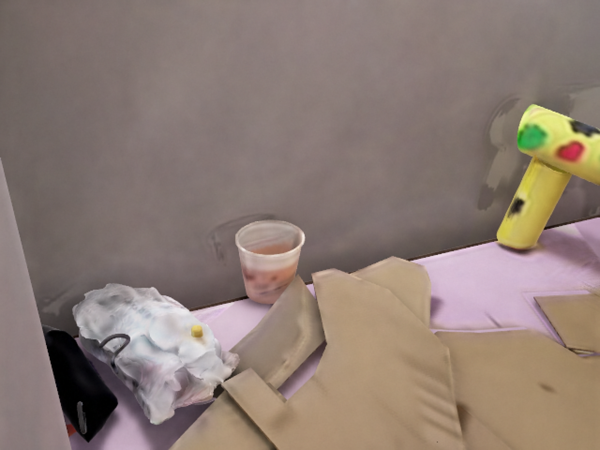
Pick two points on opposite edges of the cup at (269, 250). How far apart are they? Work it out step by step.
Real size ≈ 8.9 cm
Endpoints: (269, 220), (269, 303)
Size in the image = 303 − 220 = 83 px
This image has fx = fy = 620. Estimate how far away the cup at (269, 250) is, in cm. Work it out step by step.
Depth = focal length × real size ÷ size in the image = 620 × 8.9 ÷ 83 = 66.5 cm
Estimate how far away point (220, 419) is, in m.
0.478
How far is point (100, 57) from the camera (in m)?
0.550
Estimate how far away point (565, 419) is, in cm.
51.6
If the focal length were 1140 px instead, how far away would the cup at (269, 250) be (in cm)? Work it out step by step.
Depth = focal length × real size ÷ size in the image = 1140 × 8.9 ÷ 83 = 122.2 cm
